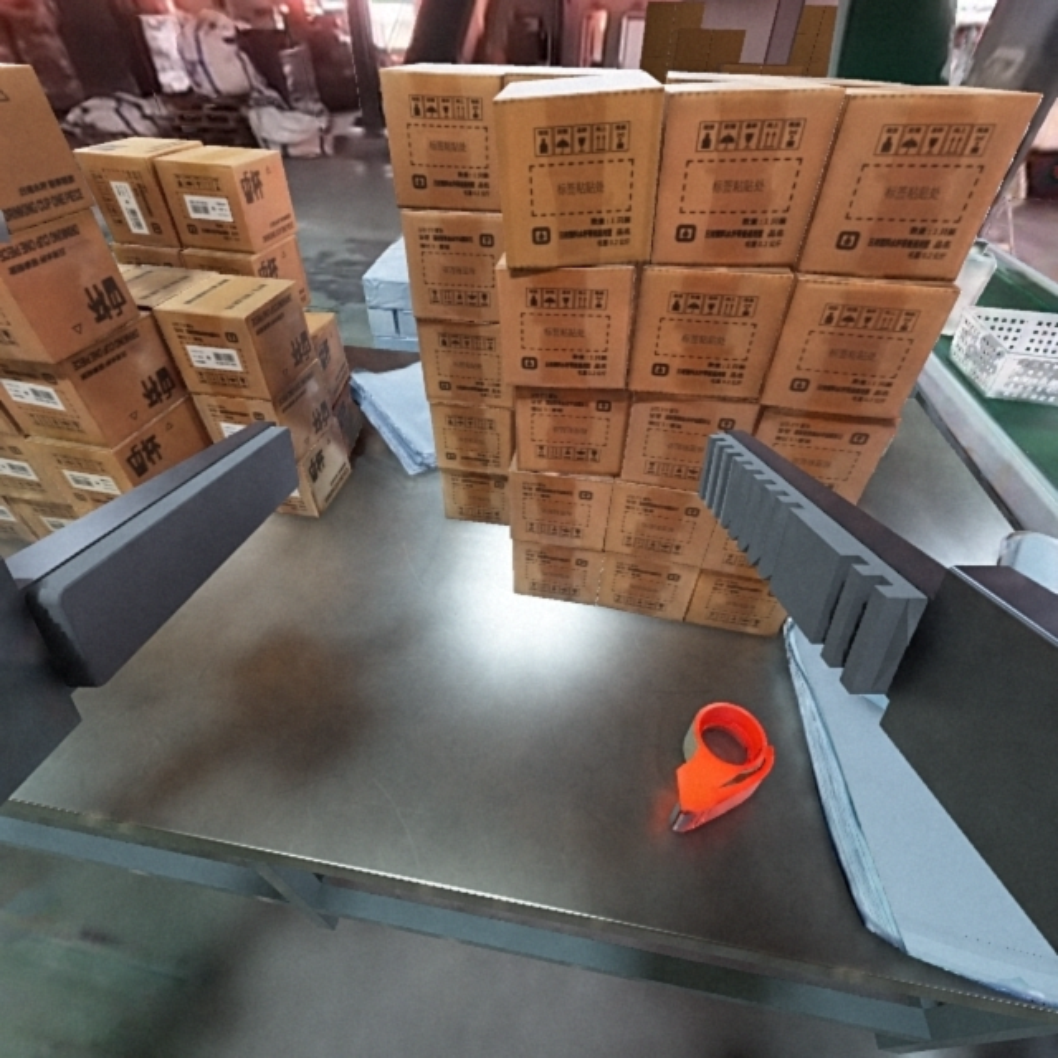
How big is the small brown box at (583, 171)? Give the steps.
Actual span ≈ 12.7 cm
Edges: (499, 178), (657, 166)
Span in the image = √((657 − 499)² + (178 − 166)²) = 158 px
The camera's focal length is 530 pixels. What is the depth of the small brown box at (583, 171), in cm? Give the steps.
Depth = focal length × actual span / span in the image = 530 × 12.7 / 158 = 42.6 cm
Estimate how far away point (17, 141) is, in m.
0.516
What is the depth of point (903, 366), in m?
0.483
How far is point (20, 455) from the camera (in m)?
0.711
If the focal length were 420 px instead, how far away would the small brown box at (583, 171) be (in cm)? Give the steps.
Depth = focal length × actual span / span in the image = 420 × 12.7 / 158 = 33.8 cm
